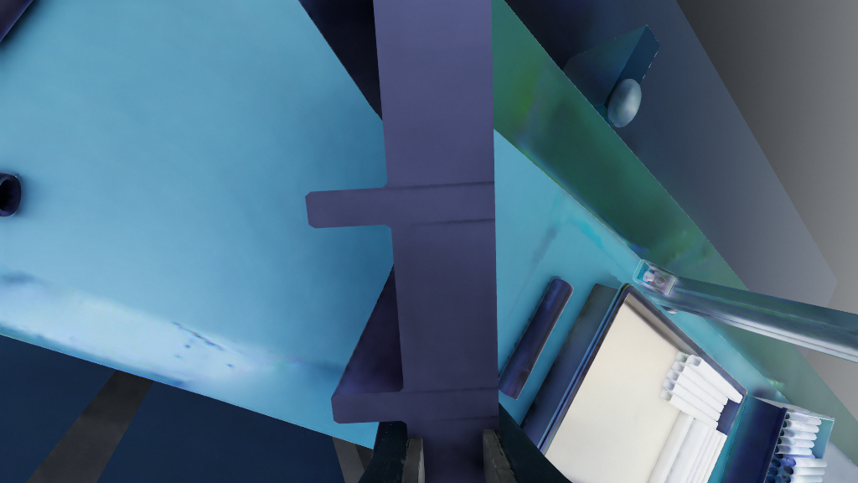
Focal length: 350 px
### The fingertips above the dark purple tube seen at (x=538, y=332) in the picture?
No.

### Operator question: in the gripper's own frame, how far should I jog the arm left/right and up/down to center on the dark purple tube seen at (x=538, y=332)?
150 millimetres to the right, 213 millimetres down.

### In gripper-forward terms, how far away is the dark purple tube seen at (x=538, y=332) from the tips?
352 millimetres.

